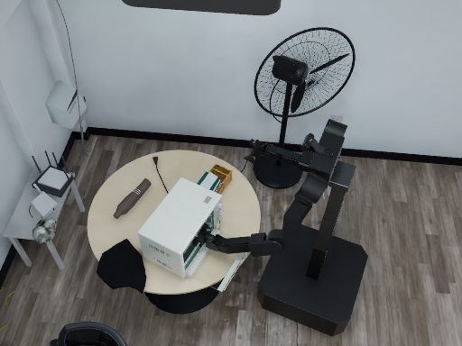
Operator: Tell me how wide the black cloth @ (116,271) is.
Robot: Just about 0.8 ft.
Operator: Which sits further from the lens, the standing fan @ (285,67) or the black cloth @ (116,271)?
Robot: The standing fan lies farther out.
Operator: Camera distance of the dark brown container @ (131,203)?
Robot: It's roughly 9.4 ft from the lens.
